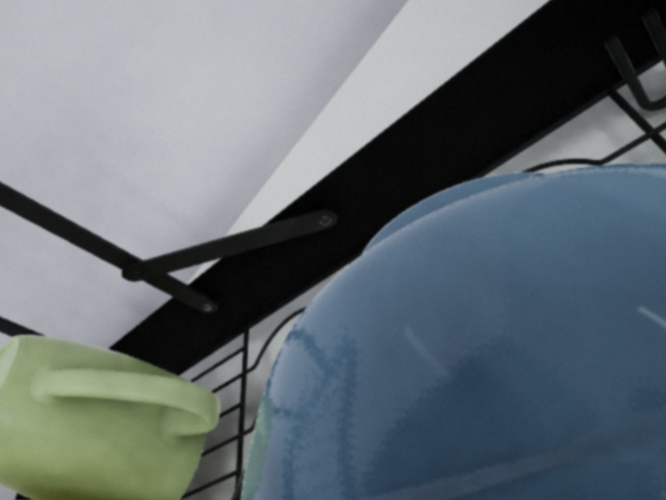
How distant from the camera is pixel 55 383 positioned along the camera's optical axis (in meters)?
0.216

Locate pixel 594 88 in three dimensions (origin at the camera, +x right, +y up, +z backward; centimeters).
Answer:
(10.3, 6.4, -20.5)

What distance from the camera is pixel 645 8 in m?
0.183

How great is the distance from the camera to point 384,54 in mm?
409

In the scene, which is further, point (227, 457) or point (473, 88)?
point (227, 457)

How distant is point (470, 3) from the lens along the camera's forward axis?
35.8 centimetres

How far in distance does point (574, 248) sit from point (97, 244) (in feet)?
0.747

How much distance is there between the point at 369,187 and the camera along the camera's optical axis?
23.1 centimetres

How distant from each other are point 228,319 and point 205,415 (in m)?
0.074

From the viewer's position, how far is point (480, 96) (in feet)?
0.664

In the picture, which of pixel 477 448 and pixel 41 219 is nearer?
pixel 477 448

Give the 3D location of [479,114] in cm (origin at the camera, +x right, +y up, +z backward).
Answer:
(6.0, 5.6, -20.9)

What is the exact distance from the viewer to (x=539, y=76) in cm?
19.9

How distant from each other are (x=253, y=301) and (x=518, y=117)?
0.165 meters

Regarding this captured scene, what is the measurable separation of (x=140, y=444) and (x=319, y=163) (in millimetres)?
239

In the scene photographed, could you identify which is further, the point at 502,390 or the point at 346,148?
the point at 346,148

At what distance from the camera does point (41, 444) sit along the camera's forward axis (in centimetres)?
21.3

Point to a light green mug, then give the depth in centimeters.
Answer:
(32, 428), 21.2 centimeters
